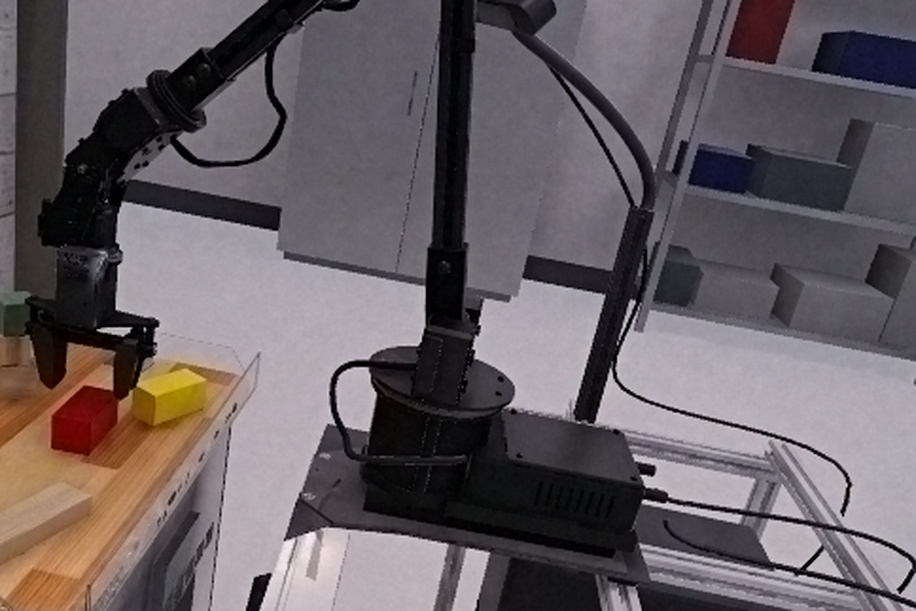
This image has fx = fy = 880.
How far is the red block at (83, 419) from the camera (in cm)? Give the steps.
True size ≈ 3.8 cm
Edges: (66, 402), (102, 438)
Size in the image = √((102 - 66)² + (438 - 402)²) = 51 px
Distance from the camera = focal length × true size / size in the image = 880 × 3.8 / 51 = 65.6 cm
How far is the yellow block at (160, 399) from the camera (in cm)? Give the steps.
True size ≈ 6.6 cm
Edges: (130, 408), (205, 386)
Size in the image = √((205 - 130)² + (408 - 386)²) = 78 px
Distance from the camera = focal length × true size / size in the image = 880 × 6.6 / 78 = 74.5 cm
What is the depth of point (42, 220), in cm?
61.0
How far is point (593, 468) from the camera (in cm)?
60.2
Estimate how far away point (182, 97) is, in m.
0.574
